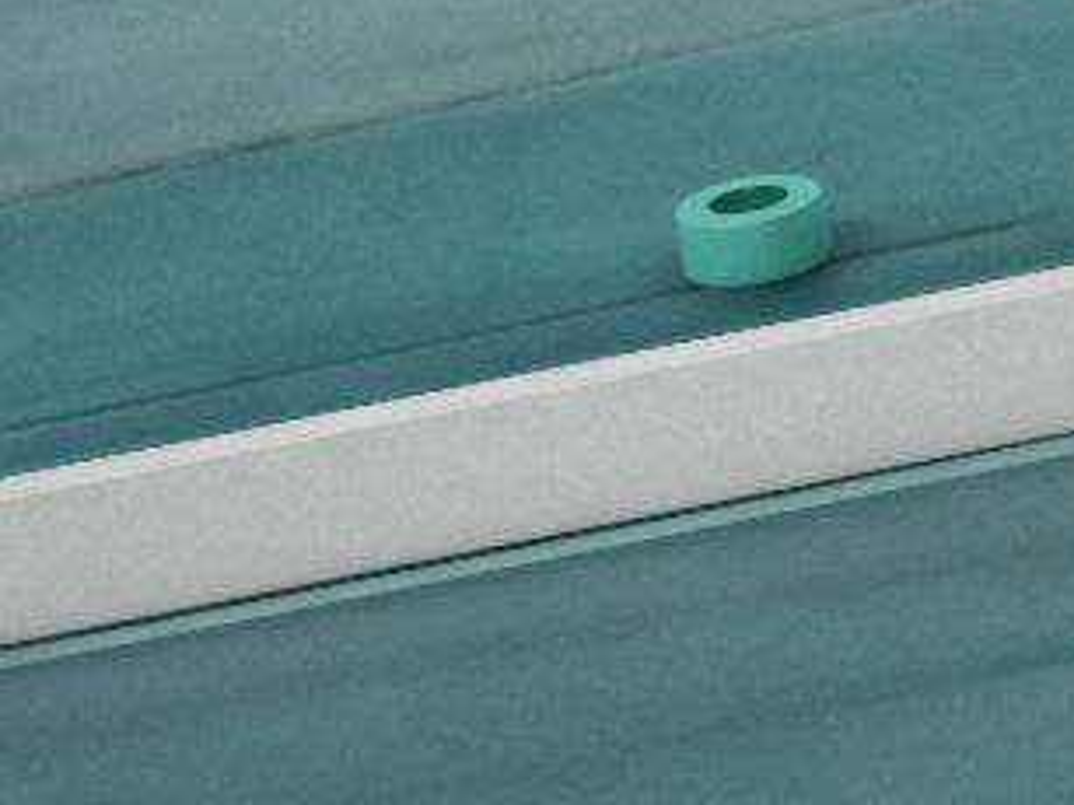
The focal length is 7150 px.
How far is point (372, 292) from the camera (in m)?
2.11
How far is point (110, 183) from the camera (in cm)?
225.6
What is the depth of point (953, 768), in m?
1.69
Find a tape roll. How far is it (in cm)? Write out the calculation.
Position in the image: (743, 211)
Edge pixels: (682, 243), (825, 217)
Apparent size = sqrt((825 - 682)^2 + (243 - 217)^2) = 145 px
Actual size: about 4.2 cm
Depth = focal length * actual size / apparent size = 7150 * 4.2 / 145 = 207.1 cm
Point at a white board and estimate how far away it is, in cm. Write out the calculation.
Position in the image: (711, 407)
Edge pixels: (616, 357), (648, 517)
Apparent size = sqrt((648 - 616)^2 + (517 - 357)^2) = 163 px
Actual size: about 4.3 cm
Depth = focal length * actual size / apparent size = 7150 * 4.3 / 163 = 188.6 cm
